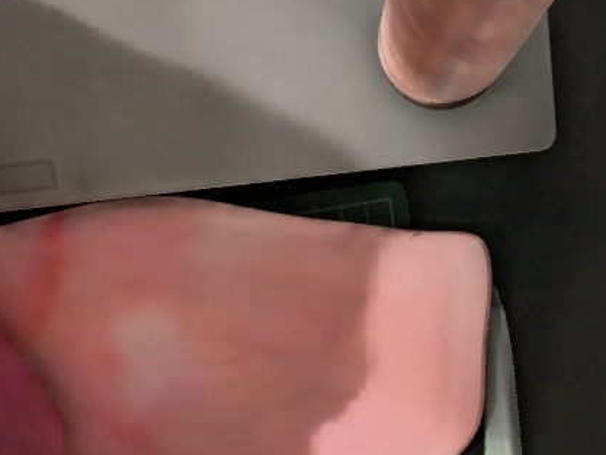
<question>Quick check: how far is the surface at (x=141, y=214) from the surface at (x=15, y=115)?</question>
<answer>5.6 cm.</answer>
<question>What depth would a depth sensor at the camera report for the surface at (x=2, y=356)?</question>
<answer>21.9 cm.</answer>
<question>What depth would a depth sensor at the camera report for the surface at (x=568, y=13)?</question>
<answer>26.2 cm.</answer>
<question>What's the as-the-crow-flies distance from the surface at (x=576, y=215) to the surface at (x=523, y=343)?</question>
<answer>5.8 cm.</answer>
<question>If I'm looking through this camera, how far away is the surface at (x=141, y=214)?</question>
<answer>25.8 cm.</answer>
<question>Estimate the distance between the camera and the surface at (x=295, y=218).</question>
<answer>26.1 cm.</answer>
